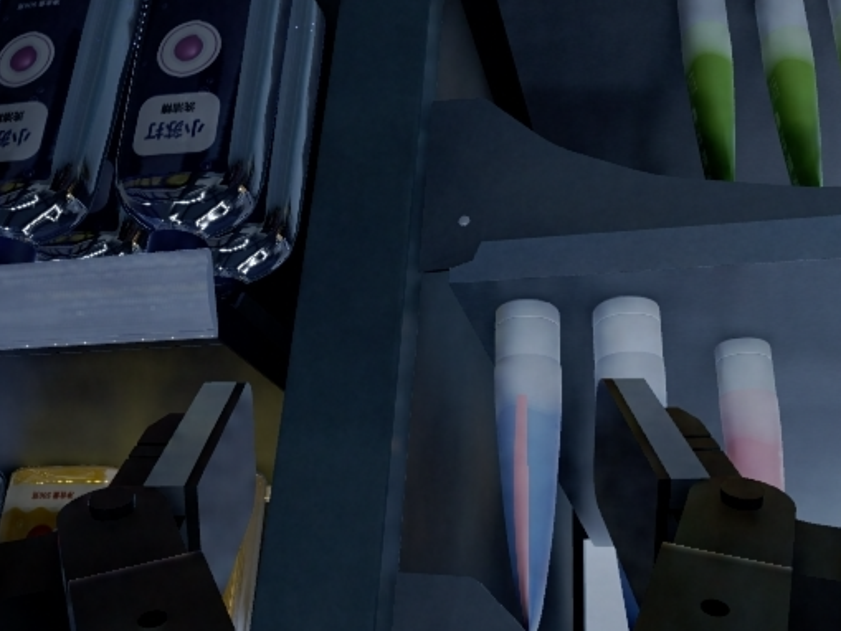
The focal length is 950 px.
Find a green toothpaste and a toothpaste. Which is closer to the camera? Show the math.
Green toothpaste: pixel (785, 66), depth ≈ 61.3 cm
Toothpaste: pixel (537, 339), depth ≈ 47.7 cm
Comparison: 47.7 < 61.3
Answer: toothpaste
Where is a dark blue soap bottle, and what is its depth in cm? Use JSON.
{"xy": [48, 20], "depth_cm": 59.2}
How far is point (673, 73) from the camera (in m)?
0.744
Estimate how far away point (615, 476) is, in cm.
14.2
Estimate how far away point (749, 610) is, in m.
0.082
